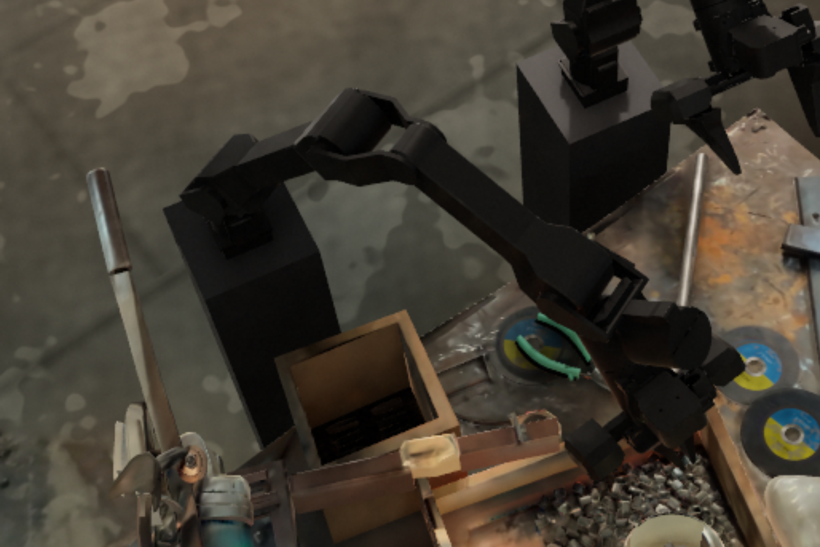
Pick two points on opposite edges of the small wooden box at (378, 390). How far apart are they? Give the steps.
Real span ≈ 14.5 cm
Opposite edges: (293, 419), (435, 372)
Span in pixels = sqrt((435 - 293)^2 + (419 - 372)^2) = 150 px
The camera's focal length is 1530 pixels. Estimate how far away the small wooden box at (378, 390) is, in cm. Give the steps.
Distance from the camera = focal length * real span / span in pixels = 1530 * 14.5 / 150 = 147.9 cm
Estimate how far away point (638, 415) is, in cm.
143.4
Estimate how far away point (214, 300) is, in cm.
172.0
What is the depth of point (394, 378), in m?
1.607
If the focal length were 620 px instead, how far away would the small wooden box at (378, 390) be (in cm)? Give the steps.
Distance from the camera = focal length * real span / span in pixels = 620 * 14.5 / 150 = 59.9 cm
